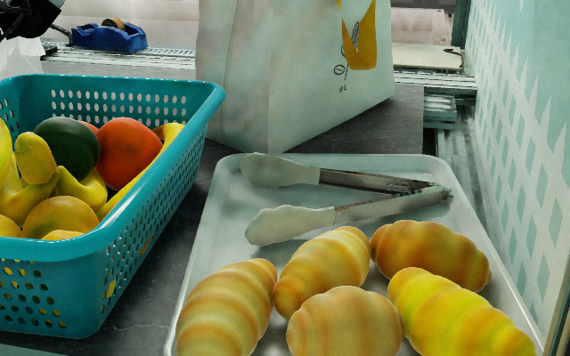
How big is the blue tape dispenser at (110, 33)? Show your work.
Real size ≈ 15.5 cm
Opposite edges: (72, 28), (146, 38)
Size in the image = sqrt((146 - 72)^2 + (38 - 28)^2) = 75 px
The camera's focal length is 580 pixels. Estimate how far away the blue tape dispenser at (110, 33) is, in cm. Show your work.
Depth = focal length * real size / size in the image = 580 * 15.5 / 75 = 119.9 cm
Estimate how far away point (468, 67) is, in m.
1.098
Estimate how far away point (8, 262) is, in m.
0.381
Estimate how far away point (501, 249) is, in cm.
63.8
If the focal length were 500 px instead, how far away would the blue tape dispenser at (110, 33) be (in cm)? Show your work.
Depth = focal length * real size / size in the image = 500 * 15.5 / 75 = 103.3 cm
